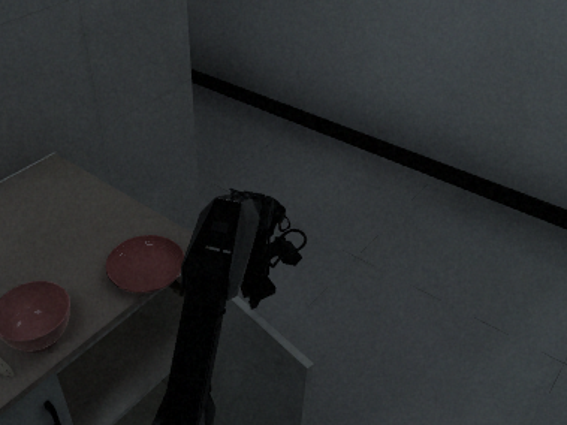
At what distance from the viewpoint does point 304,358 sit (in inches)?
44.80

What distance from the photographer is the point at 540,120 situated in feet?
8.160

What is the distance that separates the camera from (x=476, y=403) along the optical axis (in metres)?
1.985

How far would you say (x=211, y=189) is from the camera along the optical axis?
277.9cm

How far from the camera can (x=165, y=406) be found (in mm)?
812

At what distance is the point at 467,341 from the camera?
2171 millimetres

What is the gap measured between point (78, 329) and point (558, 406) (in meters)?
1.581

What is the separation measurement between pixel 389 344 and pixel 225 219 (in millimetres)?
1471

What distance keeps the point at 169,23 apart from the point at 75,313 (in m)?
0.998

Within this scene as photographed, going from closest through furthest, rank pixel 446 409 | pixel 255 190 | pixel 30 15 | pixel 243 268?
1. pixel 243 268
2. pixel 30 15
3. pixel 446 409
4. pixel 255 190

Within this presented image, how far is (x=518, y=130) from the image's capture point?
100.96 inches

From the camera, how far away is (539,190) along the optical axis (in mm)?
2653

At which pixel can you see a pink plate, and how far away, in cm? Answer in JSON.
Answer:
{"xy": [147, 256], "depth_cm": 128.1}

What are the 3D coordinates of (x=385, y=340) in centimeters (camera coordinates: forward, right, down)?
(215.3, 35.1, 45.1)

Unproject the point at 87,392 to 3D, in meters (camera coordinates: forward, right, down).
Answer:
(1.434, -0.494, 0.454)

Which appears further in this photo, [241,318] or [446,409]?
[446,409]

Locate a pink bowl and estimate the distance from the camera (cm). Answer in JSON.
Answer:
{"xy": [30, 325], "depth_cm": 111.4}

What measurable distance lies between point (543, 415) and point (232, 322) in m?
1.208

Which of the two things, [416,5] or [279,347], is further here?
[416,5]
